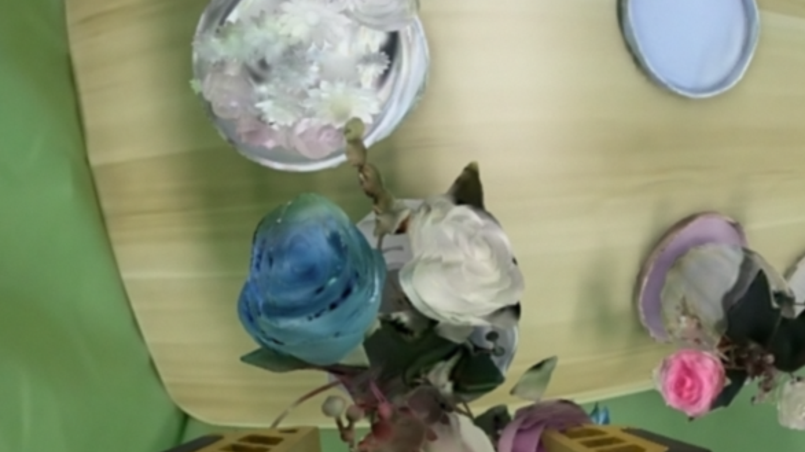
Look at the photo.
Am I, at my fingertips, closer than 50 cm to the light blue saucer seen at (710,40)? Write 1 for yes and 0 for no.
1
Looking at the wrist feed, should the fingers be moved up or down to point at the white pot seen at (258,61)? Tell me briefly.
Should be up.
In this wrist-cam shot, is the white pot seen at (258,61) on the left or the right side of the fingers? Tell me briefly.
Looks like left.
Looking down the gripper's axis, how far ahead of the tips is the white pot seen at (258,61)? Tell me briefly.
2.9 cm or so.
